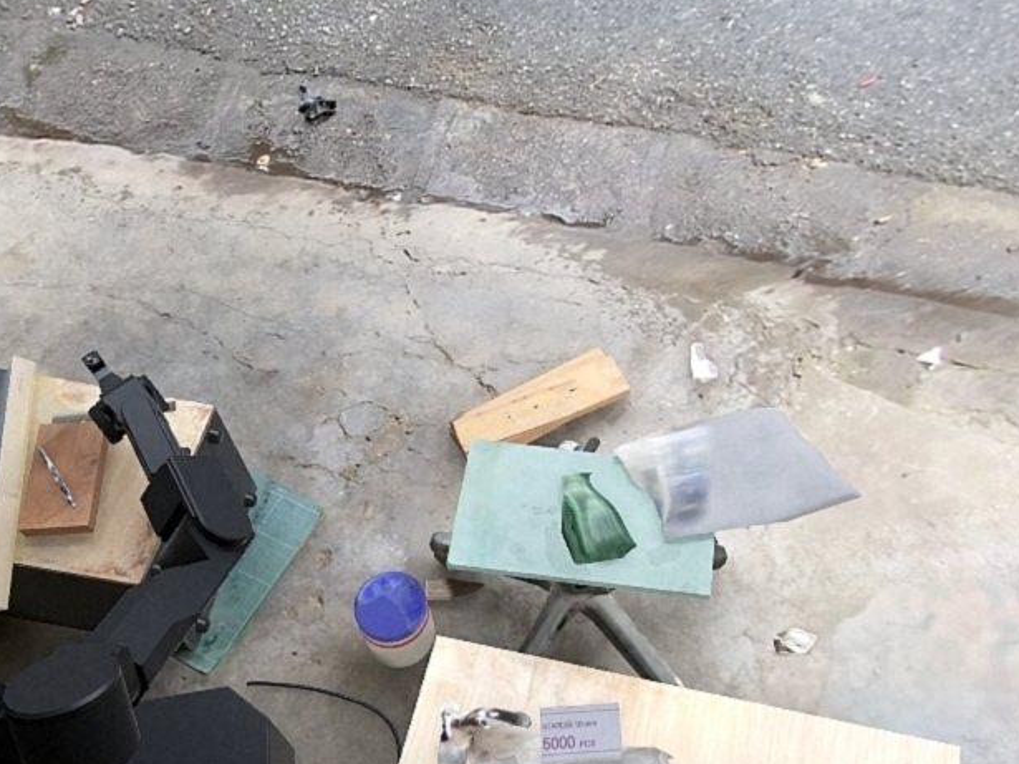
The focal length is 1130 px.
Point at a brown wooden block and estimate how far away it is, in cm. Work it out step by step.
Position in the image: (40, 514)
Edge pixels: (55, 535), (74, 422)
Size in pixels = sqrt((74 - 55)^2 + (535 - 422)^2) = 115 px
True size ≈ 19.6 cm
Distance = focal length * true size / size in pixels = 1130 * 19.6 / 115 = 192.6 cm
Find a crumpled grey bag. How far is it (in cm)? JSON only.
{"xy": [489, 751], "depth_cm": 181.4}
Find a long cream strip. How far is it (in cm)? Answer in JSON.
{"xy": [5, 524], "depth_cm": 182.4}
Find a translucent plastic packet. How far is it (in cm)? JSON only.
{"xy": [690, 464], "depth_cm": 188.6}
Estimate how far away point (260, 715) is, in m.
1.803
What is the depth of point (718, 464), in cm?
188.5
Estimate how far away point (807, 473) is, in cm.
187.6
